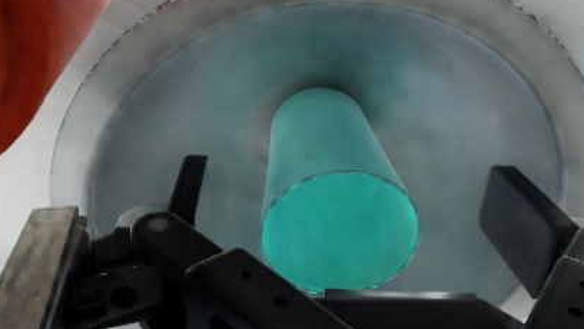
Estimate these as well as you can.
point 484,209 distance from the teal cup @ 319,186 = 3 inches
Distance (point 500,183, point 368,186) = 2 inches
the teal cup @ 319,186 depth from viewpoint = 8 inches
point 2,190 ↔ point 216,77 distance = 3 inches
